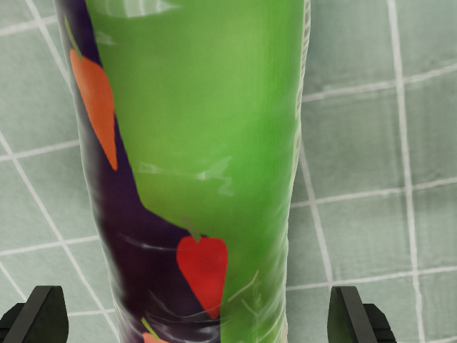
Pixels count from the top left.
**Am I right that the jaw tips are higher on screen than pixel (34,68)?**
No.

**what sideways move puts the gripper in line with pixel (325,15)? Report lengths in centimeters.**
4.2 centimeters right.

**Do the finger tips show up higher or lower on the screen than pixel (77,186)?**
Lower.

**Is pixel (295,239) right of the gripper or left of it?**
Right.

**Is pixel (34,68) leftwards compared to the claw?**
Yes.

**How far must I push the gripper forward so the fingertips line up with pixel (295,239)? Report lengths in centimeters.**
4.8 centimeters.

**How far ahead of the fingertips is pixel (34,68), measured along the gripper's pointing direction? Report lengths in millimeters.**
47 millimeters.

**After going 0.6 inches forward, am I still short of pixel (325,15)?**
Yes.

